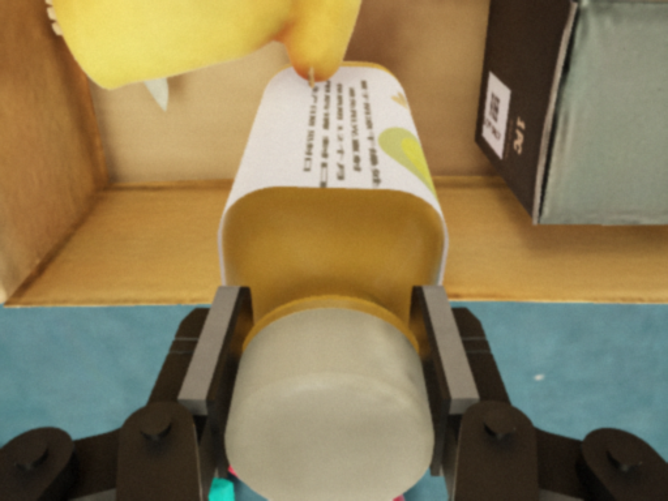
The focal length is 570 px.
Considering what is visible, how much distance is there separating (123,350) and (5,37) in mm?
231

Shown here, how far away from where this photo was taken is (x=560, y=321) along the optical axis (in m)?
0.39

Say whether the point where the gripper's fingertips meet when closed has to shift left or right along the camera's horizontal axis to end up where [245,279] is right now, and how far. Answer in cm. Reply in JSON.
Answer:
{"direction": "left", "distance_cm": 2.1}

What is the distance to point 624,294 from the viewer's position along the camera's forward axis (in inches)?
9.68

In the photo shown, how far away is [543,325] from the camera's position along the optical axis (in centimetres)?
39.3

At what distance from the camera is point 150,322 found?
1.268ft

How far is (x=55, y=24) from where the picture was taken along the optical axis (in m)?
0.18

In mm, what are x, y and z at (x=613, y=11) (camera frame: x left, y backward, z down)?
(-95, -192, -81)

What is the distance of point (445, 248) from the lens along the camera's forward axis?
152 millimetres

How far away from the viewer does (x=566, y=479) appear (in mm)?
91

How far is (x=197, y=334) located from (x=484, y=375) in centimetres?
6.0

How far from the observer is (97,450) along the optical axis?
0.10 meters

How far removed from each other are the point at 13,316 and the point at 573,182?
355 millimetres

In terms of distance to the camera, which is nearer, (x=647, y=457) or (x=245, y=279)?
(x=647, y=457)

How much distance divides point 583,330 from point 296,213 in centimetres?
32.5

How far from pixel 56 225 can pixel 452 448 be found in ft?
0.77

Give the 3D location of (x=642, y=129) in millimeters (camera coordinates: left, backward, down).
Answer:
(-117, -214, -46)

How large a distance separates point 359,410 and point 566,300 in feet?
0.55

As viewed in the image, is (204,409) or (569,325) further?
(569,325)

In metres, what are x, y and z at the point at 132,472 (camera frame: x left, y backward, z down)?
(0.031, -0.087, 0.034)

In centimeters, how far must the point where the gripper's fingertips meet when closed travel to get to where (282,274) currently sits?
1.7

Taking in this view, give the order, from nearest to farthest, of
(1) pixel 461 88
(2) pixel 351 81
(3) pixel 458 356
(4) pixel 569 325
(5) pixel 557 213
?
1. (3) pixel 458 356
2. (2) pixel 351 81
3. (5) pixel 557 213
4. (1) pixel 461 88
5. (4) pixel 569 325

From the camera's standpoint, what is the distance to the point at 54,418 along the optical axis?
0.43 m

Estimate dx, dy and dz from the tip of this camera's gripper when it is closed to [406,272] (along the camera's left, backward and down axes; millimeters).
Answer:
(-18, -3, -13)

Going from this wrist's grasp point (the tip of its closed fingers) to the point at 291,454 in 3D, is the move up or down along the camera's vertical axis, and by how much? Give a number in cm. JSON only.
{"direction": "down", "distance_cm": 2.1}

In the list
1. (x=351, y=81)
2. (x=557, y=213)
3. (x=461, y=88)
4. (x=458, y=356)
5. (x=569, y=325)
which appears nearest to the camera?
(x=458, y=356)

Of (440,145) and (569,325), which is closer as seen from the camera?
(440,145)
